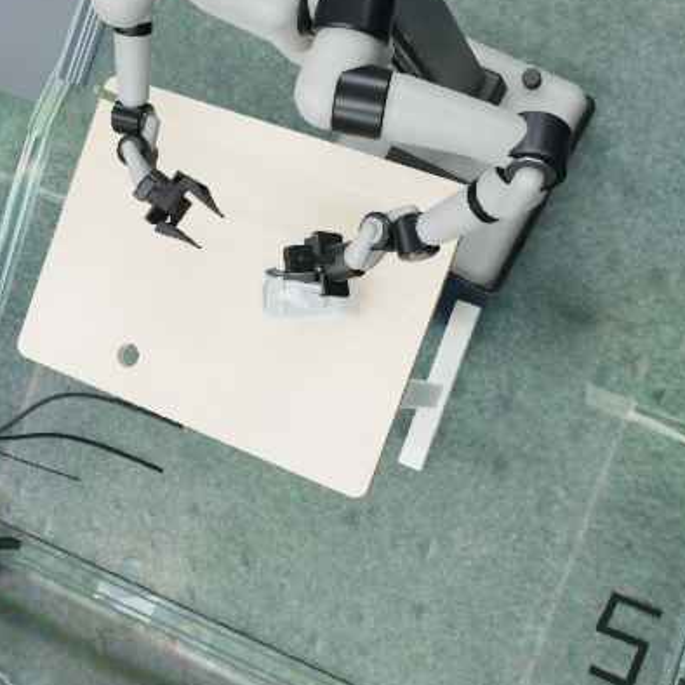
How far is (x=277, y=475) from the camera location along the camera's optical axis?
2.549m

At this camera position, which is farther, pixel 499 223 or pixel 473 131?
pixel 499 223

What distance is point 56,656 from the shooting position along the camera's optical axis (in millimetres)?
2706

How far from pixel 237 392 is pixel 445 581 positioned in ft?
2.565

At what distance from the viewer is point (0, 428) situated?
9.159ft

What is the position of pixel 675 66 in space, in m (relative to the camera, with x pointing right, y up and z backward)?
(0.749, 0.620, -2.321)

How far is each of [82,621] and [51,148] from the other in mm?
1274

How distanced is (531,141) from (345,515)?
1433 mm

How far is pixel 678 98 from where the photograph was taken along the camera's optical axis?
231.4 cm

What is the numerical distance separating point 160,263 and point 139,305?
0.304 feet

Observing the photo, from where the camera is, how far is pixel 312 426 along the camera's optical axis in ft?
6.250

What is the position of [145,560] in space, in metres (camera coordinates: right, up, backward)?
(-0.510, -0.564, -2.645)

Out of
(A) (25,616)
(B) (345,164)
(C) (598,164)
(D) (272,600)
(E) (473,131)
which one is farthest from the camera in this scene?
(A) (25,616)

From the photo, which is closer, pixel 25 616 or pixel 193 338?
pixel 193 338

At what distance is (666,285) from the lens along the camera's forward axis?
7.524 feet

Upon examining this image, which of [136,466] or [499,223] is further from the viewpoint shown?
[136,466]

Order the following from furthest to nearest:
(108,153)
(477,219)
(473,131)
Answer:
(108,153) > (477,219) > (473,131)

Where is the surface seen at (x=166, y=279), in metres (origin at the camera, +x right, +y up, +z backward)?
(-0.346, 0.124, -2.020)

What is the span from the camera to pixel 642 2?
235.4cm

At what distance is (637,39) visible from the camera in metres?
2.351

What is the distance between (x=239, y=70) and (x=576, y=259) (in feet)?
3.269

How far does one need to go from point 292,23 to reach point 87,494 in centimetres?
176.1

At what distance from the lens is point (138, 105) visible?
1.765 metres
